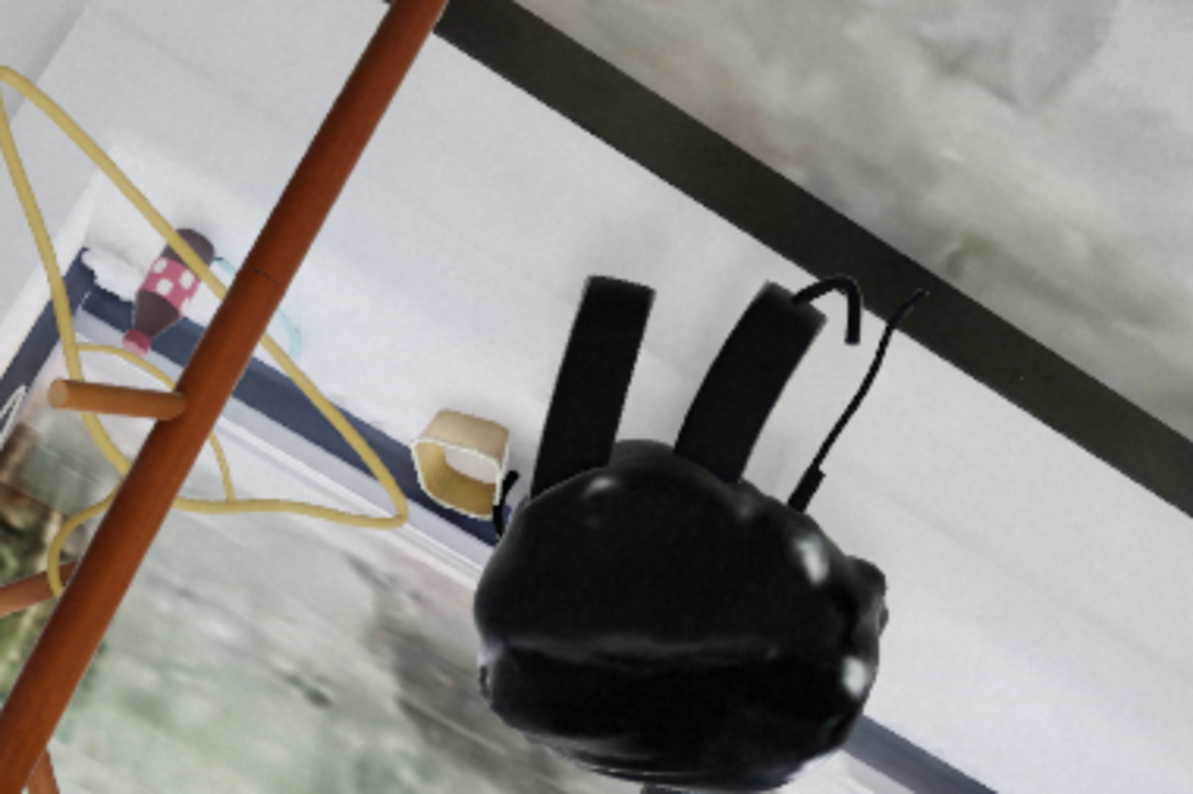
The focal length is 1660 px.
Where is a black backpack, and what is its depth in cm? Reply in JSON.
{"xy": [711, 651], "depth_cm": 155.2}
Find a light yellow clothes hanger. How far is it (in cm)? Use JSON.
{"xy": [29, 214], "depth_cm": 93.5}
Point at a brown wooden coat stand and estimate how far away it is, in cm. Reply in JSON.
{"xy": [98, 591], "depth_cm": 93.8}
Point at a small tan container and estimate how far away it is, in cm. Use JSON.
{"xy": [475, 450], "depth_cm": 173.9}
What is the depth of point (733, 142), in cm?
181.8
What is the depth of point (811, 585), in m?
1.587
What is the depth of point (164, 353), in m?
1.846
